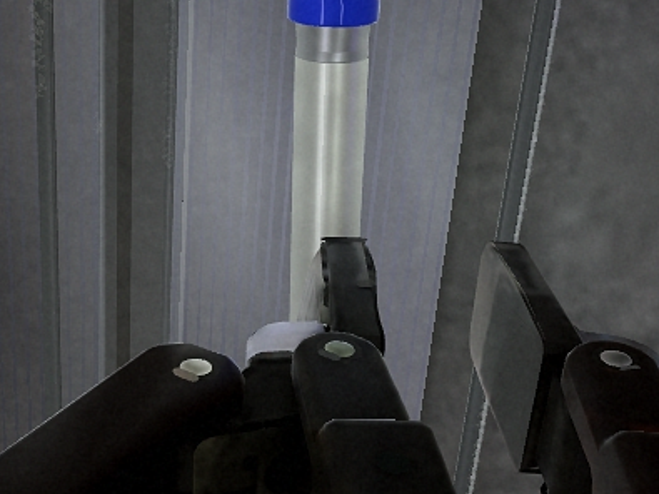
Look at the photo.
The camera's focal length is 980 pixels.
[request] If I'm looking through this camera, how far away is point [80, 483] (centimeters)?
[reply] 9.7 cm
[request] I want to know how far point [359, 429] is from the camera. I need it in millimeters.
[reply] 101 mm
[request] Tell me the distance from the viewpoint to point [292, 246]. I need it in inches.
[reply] 8.1 in
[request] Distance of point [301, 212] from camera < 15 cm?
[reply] no
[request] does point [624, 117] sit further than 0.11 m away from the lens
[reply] yes
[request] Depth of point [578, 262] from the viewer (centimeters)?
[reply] 21.8 cm
